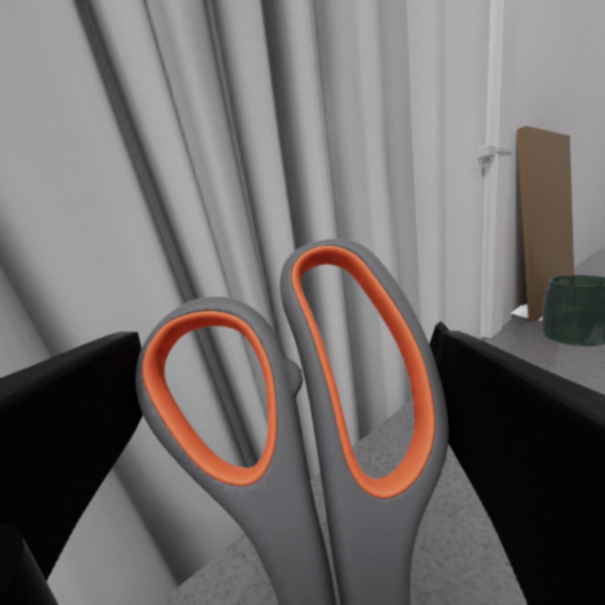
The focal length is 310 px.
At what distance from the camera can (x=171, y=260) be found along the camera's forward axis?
0.31 meters

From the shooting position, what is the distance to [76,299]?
24.0 cm

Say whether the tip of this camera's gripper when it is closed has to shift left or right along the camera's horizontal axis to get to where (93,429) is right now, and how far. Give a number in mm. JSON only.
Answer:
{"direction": "left", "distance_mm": 41}

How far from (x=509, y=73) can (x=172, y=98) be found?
62.4 cm

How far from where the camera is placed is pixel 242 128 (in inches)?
12.21

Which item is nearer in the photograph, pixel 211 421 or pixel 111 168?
pixel 111 168

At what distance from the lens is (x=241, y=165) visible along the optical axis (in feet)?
1.08

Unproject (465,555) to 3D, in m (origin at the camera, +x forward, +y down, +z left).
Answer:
(0.274, 0.224, -0.144)

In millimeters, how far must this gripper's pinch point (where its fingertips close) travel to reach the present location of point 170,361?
236

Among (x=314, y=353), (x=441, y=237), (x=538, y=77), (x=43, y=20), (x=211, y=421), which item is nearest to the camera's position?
(x=314, y=353)

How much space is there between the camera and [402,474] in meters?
0.07

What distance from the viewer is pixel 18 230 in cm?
21.8

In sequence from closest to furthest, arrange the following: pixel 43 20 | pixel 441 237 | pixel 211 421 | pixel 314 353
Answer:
pixel 314 353 → pixel 43 20 → pixel 211 421 → pixel 441 237

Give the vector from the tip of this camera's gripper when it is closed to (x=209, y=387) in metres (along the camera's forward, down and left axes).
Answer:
(0.235, 0.072, 0.093)

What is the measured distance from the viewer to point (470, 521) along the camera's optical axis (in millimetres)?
302

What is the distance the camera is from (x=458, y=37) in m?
0.48

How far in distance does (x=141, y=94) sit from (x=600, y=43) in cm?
153.1

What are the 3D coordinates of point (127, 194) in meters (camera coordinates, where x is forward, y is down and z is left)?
(0.252, -0.088, 0.142)

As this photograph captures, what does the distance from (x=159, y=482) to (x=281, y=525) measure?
30.2 cm

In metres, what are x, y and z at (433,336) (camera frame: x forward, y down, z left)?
(0.090, 0.010, -0.038)

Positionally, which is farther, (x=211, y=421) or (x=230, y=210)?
(x=211, y=421)

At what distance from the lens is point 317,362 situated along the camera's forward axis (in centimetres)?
7.8

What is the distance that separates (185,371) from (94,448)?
0.24 metres

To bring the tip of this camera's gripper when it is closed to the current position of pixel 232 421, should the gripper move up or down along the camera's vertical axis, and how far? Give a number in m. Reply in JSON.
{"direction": "down", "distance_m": 0.126}

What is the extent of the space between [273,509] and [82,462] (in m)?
0.04

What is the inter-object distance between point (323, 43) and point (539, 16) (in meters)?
0.65

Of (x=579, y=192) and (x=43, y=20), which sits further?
(x=579, y=192)
